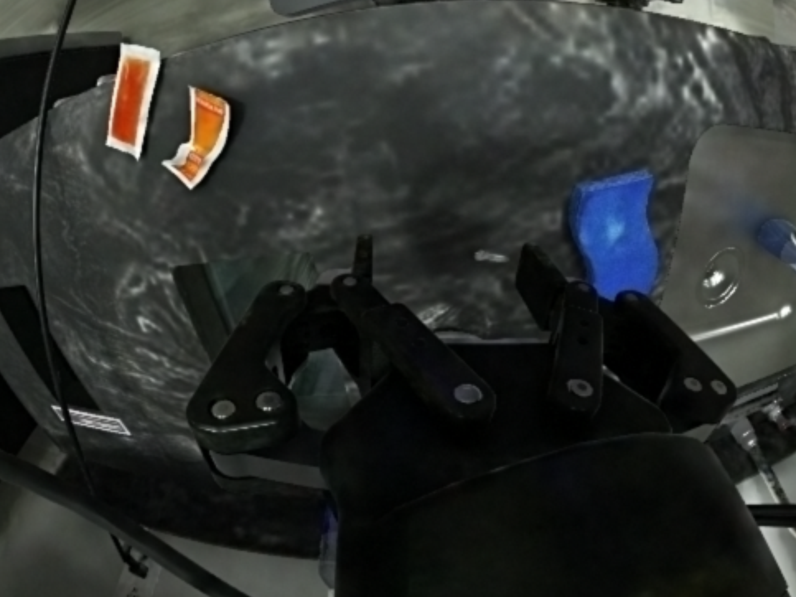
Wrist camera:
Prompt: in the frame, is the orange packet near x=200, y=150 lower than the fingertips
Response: No.

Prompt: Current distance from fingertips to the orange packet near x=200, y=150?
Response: Straight-line range from the fingertips to the orange packet near x=200, y=150: 207 mm.

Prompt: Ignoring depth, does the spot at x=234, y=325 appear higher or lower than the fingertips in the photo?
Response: In the photo, the spot at x=234, y=325 appears lower than the fingertips.

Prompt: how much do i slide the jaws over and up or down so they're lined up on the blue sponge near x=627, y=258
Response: Aligning the claw with the blue sponge in the tool frame takes 176 mm right and 50 mm down.

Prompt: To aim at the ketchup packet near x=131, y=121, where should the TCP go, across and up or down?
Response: Aligning the claw with the ketchup packet near x=131, y=121 in the tool frame takes 231 mm left and 59 mm up.

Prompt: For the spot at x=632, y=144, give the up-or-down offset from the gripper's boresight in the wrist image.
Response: On the wrist cam picture, the spot at x=632, y=144 is away from where the fingers aim, vertically, by 41 mm up.

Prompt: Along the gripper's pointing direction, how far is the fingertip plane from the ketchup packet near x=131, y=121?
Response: Depth-wise, along the approach, the ketchup packet near x=131, y=121 lies in front of the fingers by 128 mm.

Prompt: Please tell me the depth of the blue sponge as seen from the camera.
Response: The blue sponge appears at a camera distance of 279 mm.

